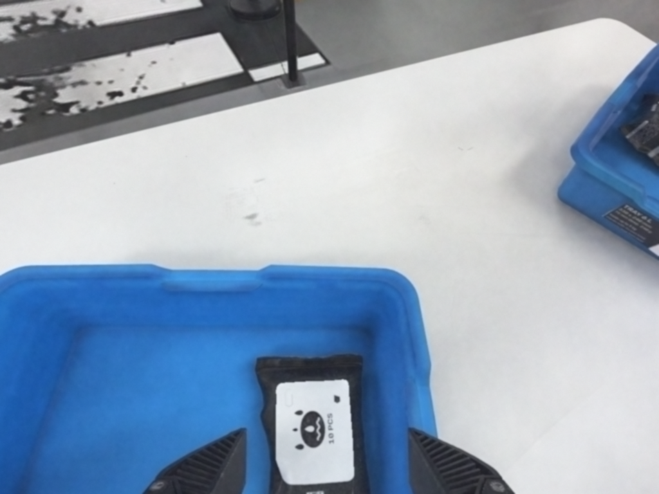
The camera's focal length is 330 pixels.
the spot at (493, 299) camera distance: 33.3cm
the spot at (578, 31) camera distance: 60.4cm
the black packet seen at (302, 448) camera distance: 22.9cm
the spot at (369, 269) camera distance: 25.6cm
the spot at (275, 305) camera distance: 27.8cm
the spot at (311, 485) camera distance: 22.2cm
